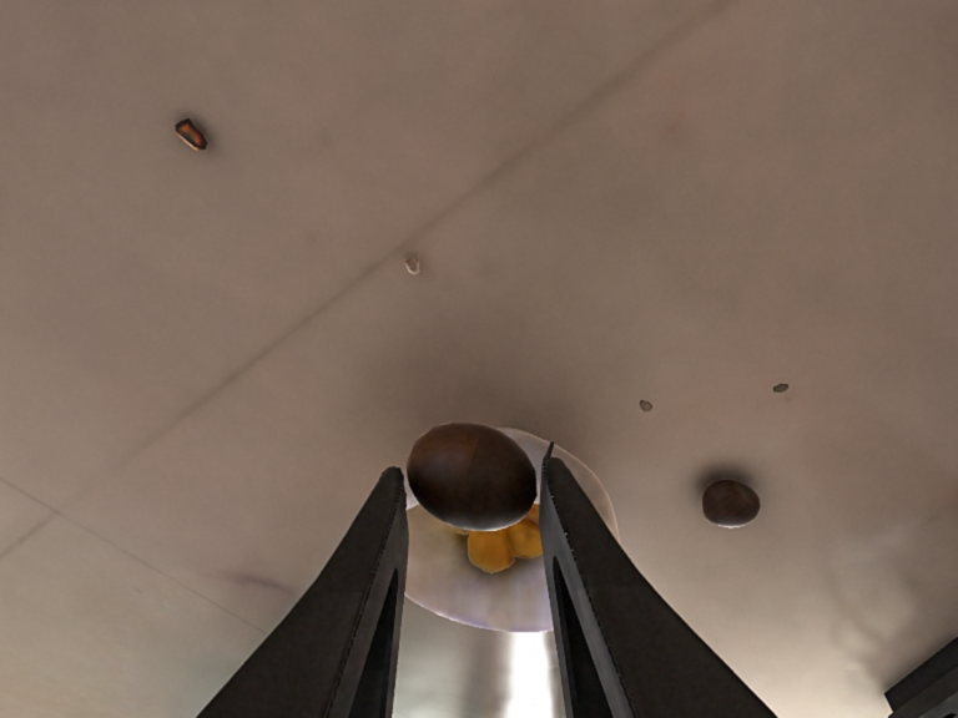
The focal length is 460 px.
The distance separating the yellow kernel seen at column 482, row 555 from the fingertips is 0.166 meters.
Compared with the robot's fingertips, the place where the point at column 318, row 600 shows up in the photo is lower.
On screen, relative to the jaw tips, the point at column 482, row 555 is lower.
